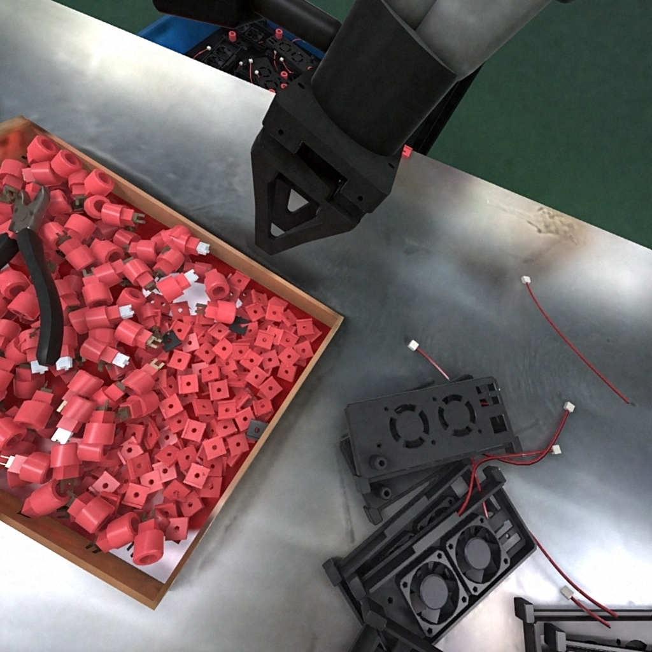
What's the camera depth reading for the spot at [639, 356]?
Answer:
38.7cm
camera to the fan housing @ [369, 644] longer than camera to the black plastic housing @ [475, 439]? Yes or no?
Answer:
no
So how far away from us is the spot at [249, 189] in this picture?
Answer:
35.0cm
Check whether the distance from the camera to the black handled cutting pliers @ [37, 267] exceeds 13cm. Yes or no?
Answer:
yes
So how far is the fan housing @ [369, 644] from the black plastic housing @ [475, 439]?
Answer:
15.5cm
